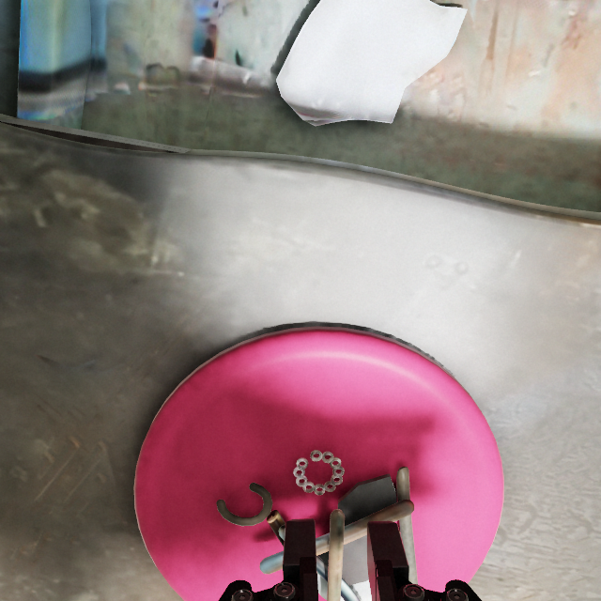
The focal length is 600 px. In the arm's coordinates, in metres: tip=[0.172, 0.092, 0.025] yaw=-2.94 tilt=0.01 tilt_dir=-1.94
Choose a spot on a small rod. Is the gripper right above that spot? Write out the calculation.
Small rod: at (333, 526)
Going straight down, the gripper lands at: (339, 523)
Gap right in the picture ≈ -0.001 m
Gap up in the picture ≈ -0.001 m
Picture right, in the arm's axes = (cos(yaw), sin(yaw)) = (cos(-2.94), sin(-2.94)) = (-0.980, -0.200)
Picture up, in the arm's axes = (-sin(yaw), cos(yaw)) = (0.200, -0.980)
Move = gap right × picture right + gap up × picture up = -0.001 × (-0.980, -0.200) + (-0.001) × (0.200, -0.980) = (0.001, 0.001) m
Goal = tip + move = (0.172, 0.092) + (0.001, 0.001) = (0.173, 0.093) m
Distance to move = √(0.001² + 0.001²) = 0.001 m
Lined up (within 0.02 m)? 0.001 < 0.02, so yes
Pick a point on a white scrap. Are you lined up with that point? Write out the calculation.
White scrap: at (384, 55)
Going straight down, the gripper lands at: (339, 523)
Gap right in the picture ≈ 0.023 m
Gap up in the picture ≈ 0.137 m
Picture right, in the arm's axes = (cos(yaw), sin(yaw)) = (cos(-2.94), sin(-2.94)) = (-0.980, -0.200)
Picture up, in the arm's axes = (-sin(yaw), cos(yaw)) = (0.200, -0.980)
Move = gap right × picture right + gap up × picture up = 0.023 × (-0.980, -0.200) + 0.137 × (0.200, -0.980) = (0.005, -0.139) m
Goal = tip + move = (0.172, 0.092) + (0.005, -0.139) = (0.177, -0.047) m
Distance to move = √(0.005² + (-0.139)²) = 0.139 m
Lined up (within 0.02 m)? 0.139 ≥ 0.02, so no
